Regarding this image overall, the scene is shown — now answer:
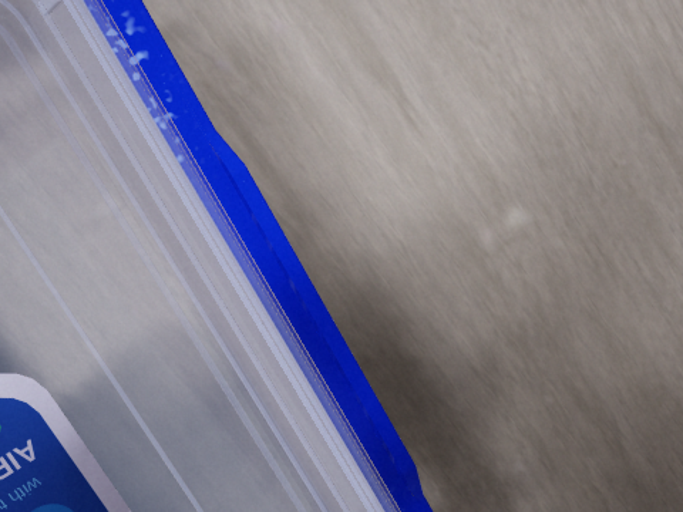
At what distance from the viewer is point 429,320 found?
0.913 ft

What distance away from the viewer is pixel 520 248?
283 millimetres

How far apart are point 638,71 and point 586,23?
0.87 inches

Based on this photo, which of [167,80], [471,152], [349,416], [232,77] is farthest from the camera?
[471,152]

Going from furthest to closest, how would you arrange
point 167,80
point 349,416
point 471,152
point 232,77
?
point 471,152 > point 232,77 > point 349,416 > point 167,80

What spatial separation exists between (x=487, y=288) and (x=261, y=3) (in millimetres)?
102

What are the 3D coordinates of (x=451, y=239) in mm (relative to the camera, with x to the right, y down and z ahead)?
(31, -5, 276)

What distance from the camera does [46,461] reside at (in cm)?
18.0

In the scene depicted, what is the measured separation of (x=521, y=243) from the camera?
0.283 metres

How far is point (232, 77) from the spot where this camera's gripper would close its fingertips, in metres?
0.159

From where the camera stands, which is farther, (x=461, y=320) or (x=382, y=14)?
(x=461, y=320)

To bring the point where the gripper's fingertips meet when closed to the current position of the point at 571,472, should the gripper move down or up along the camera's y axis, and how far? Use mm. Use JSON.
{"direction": "down", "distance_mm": 49}

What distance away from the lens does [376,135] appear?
264mm

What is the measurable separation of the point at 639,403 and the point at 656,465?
0.075 ft

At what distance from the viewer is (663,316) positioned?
0.302m

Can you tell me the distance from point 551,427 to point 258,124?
0.421 ft

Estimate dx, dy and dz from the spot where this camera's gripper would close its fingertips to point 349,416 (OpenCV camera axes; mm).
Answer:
(-2, 15, 91)

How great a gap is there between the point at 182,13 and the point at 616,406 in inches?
6.85

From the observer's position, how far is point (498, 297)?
0.930ft

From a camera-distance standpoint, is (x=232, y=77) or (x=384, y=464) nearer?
(x=384, y=464)

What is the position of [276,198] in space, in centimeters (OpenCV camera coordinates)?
(-1.7, -1.5, 25.9)

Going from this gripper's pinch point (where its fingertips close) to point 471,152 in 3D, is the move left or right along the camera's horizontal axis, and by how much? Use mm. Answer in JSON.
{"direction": "right", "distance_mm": 33}

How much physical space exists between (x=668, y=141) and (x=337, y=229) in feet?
0.345

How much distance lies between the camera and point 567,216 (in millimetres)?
286

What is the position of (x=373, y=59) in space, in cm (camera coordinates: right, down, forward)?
(0.9, -5.2, 26.0)

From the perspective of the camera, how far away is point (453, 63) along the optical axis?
0.267 meters
